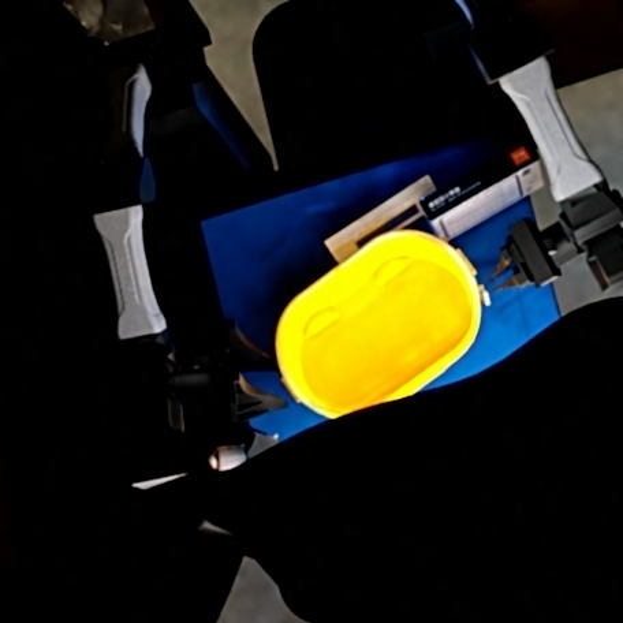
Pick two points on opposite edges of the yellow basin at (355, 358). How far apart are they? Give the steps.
Physical size: about 30.7 cm
Opposite edges: (290, 391), (467, 261)
Apparent size = sqrt((467 - 290)^2 + (391 - 261)^2) = 220 px
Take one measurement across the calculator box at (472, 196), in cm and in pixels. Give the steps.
Physical size: about 17.8 cm
Opposite edges: (427, 223), (540, 158)
Apparent size = sqrt((540 - 427)^2 + (223 - 158)^2) = 130 px
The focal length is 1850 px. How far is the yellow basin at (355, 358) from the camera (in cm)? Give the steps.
Distance = focal length * physical size / apparent size = 1850 * 30.7 / 220 = 258.2 cm
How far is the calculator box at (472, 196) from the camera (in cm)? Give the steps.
Distance = focal length * physical size / apparent size = 1850 * 17.8 / 130 = 253.3 cm
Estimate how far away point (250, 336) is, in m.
2.834
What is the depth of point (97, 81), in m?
2.943
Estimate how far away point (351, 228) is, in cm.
270.2
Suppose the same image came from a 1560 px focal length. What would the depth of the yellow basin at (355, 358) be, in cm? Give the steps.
Distance = focal length * physical size / apparent size = 1560 * 30.7 / 220 = 217.7 cm
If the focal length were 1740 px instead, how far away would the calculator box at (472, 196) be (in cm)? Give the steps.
Distance = focal length * physical size / apparent size = 1740 * 17.8 / 130 = 238.2 cm
